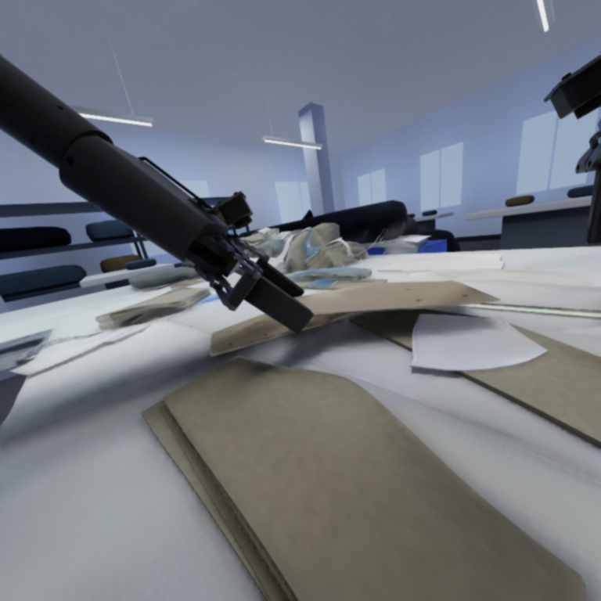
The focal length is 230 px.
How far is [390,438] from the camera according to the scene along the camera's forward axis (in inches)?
4.23

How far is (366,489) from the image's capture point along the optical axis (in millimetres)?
89

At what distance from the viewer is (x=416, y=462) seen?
9.5 cm

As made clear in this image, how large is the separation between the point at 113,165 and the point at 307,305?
186 mm

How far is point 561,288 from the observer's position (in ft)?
0.805

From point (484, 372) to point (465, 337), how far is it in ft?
0.152

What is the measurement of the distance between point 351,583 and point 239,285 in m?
0.144

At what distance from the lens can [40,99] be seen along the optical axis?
16.8cm

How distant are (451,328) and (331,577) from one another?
0.637 ft

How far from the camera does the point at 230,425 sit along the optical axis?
5.16 inches

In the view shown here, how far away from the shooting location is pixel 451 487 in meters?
0.085

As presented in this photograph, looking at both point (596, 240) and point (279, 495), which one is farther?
point (596, 240)

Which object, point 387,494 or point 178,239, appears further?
point 178,239

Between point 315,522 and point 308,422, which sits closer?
point 315,522

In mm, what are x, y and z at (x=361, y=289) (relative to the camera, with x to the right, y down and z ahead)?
(72, -14, 274)

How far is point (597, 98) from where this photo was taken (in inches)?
5.35

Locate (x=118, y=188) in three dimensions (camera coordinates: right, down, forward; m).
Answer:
(-0.126, -0.077, 0.159)

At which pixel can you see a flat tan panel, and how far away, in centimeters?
[401, 299], 22.1 centimeters
